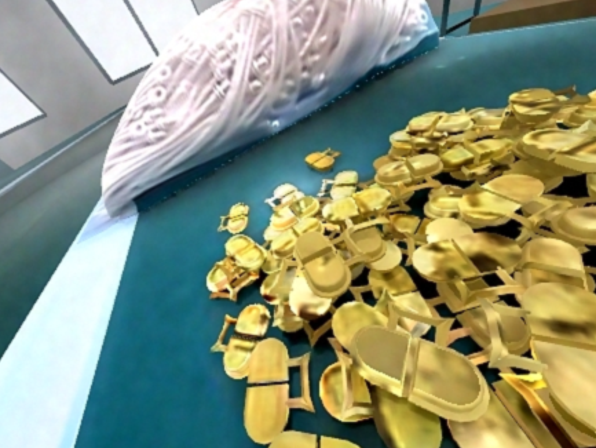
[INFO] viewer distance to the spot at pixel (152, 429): 50 mm.
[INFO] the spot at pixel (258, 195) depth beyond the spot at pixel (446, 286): 67 mm.
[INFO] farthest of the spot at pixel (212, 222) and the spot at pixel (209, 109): The spot at pixel (209, 109).
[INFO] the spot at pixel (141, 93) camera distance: 140 mm.
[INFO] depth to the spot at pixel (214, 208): 124 mm.
